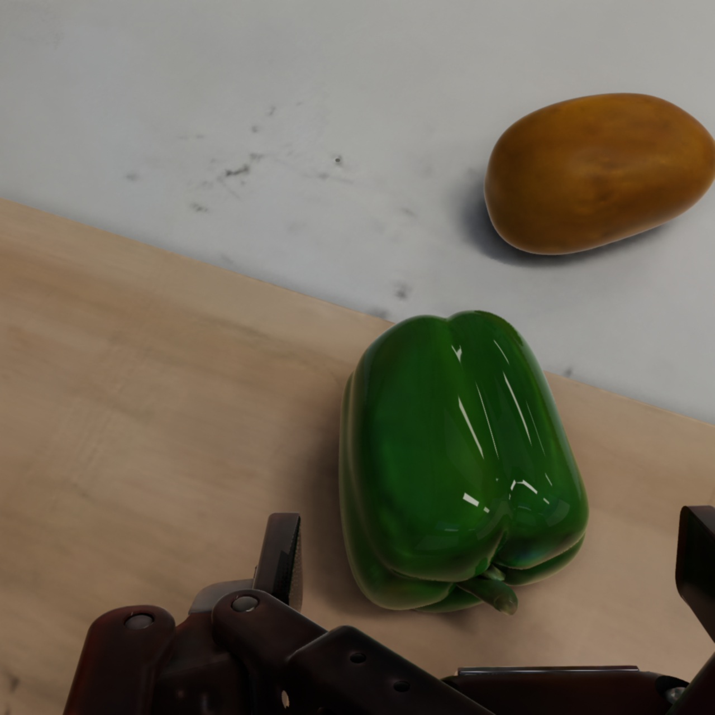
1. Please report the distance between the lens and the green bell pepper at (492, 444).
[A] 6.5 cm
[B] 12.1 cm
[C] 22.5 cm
C
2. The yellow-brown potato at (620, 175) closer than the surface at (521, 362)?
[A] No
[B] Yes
A
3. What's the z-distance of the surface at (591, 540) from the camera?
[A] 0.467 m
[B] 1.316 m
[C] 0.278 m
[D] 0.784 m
C
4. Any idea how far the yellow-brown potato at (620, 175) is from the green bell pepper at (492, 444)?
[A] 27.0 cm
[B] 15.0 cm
B
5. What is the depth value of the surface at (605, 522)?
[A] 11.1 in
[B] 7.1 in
A
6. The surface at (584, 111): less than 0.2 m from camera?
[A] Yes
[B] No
B
